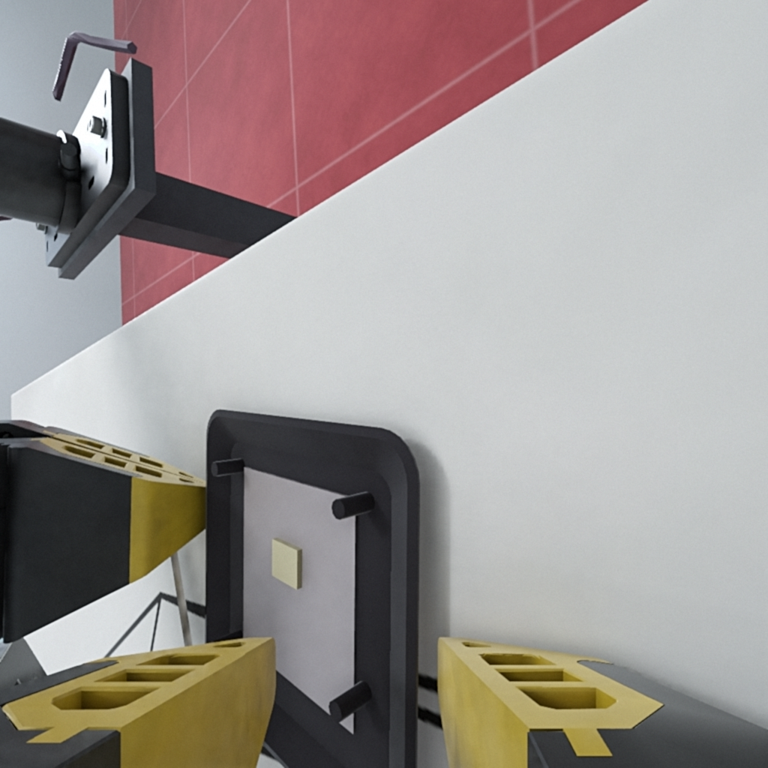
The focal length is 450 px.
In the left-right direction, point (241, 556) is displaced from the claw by 4.7 cm to the left.
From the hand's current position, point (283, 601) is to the left.
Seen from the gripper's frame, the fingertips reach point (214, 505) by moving 6.0 cm to the left, 1.8 cm up and 7.1 cm forward.
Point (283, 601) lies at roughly 14.5 cm from the camera.
